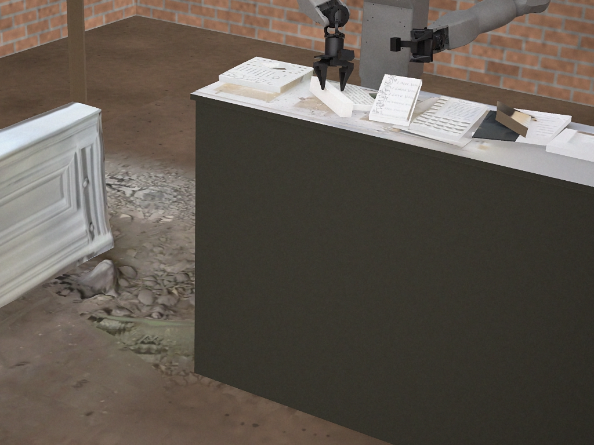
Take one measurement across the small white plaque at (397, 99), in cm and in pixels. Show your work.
Actual size ≈ 12.3 cm
Endpoints: (377, 93), (415, 105)
Size in the image = √((415 - 377)² + (105 - 93)²) = 40 px
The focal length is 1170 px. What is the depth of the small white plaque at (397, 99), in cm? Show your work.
Distance from the camera = focal length · actual size / size in the image = 1170 · 12.3 / 40 = 359.8 cm
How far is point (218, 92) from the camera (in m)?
3.586
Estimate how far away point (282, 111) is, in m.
3.460
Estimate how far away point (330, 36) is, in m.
3.484
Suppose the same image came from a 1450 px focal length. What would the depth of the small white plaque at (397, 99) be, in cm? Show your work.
Distance from the camera = focal length · actual size / size in the image = 1450 · 12.3 / 40 = 445.9 cm
